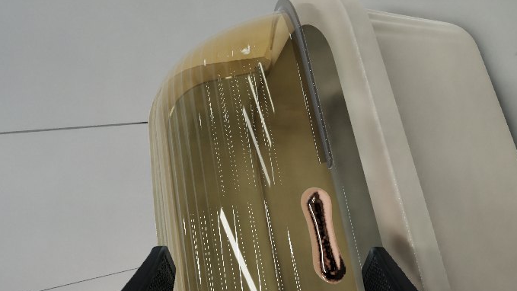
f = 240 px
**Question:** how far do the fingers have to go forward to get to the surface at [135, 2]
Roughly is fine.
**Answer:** Something like 31 centimeters.

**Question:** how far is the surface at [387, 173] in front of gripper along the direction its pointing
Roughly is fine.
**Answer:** 3 centimeters in the pointing direction.

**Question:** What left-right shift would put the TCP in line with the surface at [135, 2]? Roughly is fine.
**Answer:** 17 centimeters left or so.

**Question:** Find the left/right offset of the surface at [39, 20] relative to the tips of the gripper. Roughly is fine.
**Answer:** It's 28 centimeters left.

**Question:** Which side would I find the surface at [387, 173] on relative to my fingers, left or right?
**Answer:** My answer: right.

